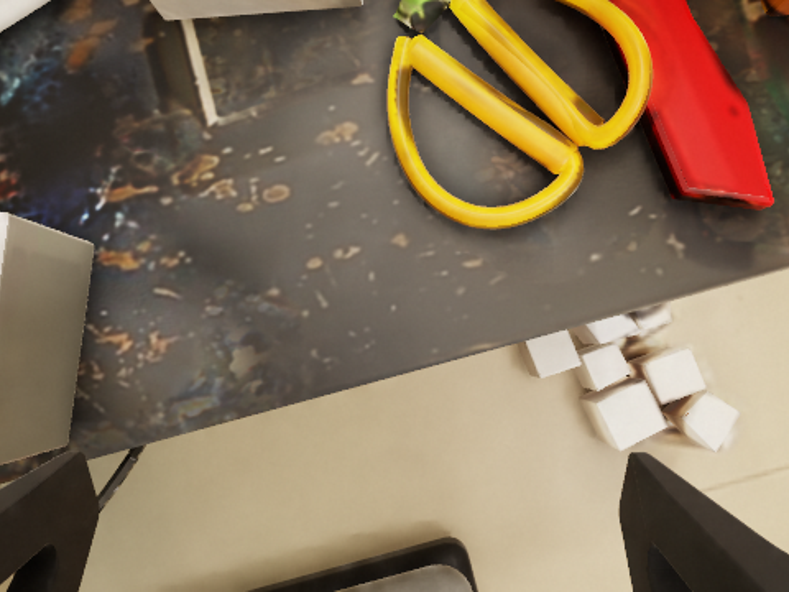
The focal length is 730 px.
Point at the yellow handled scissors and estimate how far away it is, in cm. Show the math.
Pixel: (531, 130)
Endpoints: (388, 114), (642, 114)
Apparent span = 642 − 388 = 254 px
Physical span ≈ 9.6 cm
Depth = focal length × physical span ÷ apparent span = 730 × 9.6 ÷ 254 = 27.6 cm
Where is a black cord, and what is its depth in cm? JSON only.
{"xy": [107, 492], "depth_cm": 29.9}
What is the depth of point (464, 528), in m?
0.991
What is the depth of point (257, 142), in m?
0.293
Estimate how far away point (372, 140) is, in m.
0.293
